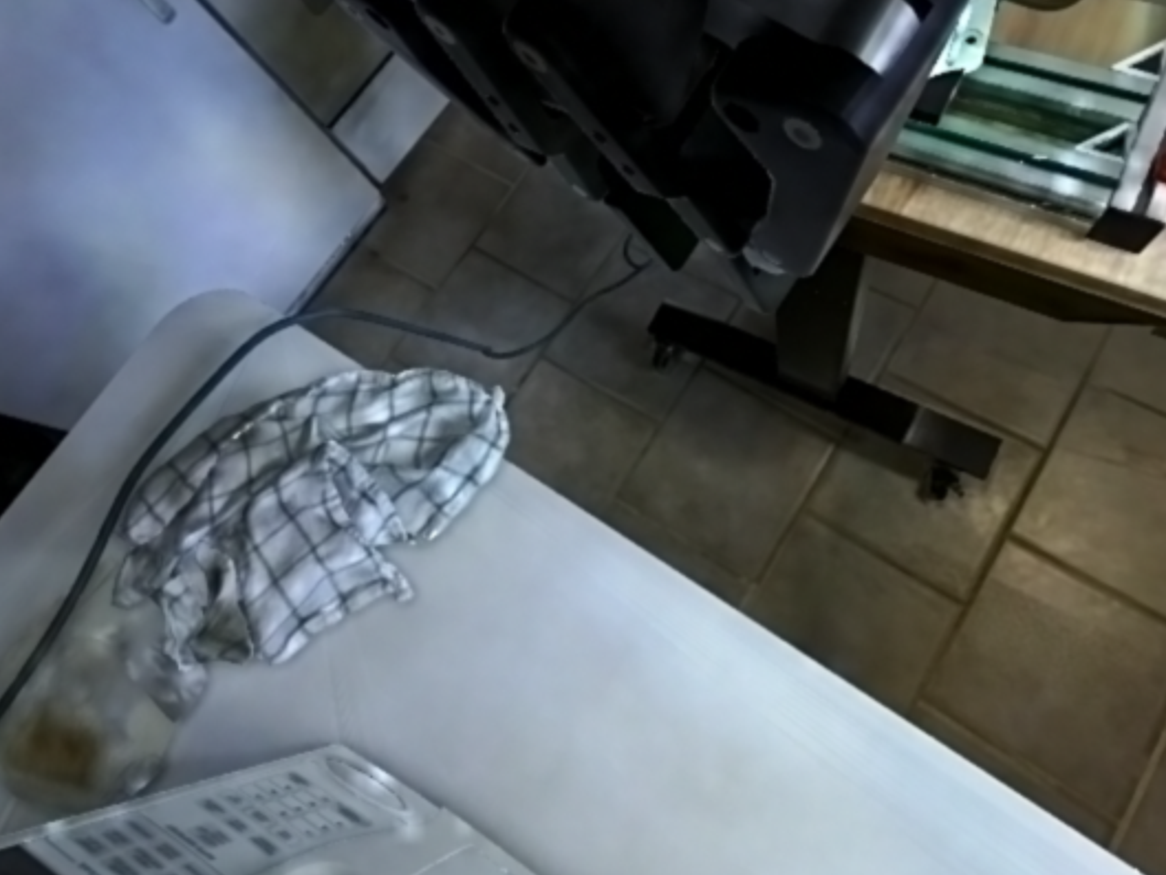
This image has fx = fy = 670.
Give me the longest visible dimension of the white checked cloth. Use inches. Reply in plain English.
It comes to about 14.4 in.

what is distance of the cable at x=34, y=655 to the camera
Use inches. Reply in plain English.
21.5 in, roughly.

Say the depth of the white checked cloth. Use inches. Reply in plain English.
21.7 in or so.

